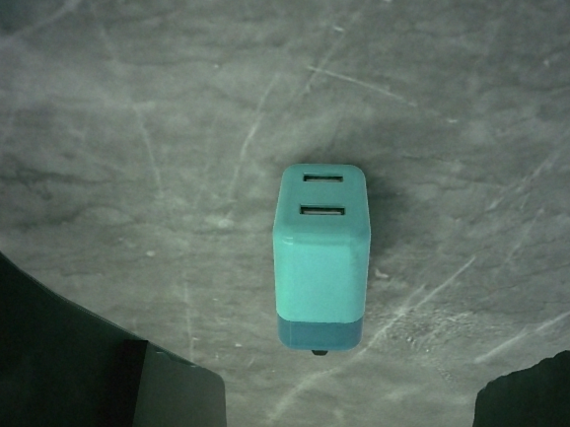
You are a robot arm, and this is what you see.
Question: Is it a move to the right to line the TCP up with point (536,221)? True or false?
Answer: true

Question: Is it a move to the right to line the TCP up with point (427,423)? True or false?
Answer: true

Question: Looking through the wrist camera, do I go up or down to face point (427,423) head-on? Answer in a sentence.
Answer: Nudge it down.

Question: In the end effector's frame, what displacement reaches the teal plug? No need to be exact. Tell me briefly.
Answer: 0.00 m left, 0.00 m up and 0.04 m forward.

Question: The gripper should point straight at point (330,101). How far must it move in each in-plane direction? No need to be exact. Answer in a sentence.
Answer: Translate 0.00 m left and 0.04 m up.

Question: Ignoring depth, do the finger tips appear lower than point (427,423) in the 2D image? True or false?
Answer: False.

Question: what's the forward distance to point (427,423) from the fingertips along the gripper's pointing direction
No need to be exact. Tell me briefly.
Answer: About 0.12 m.

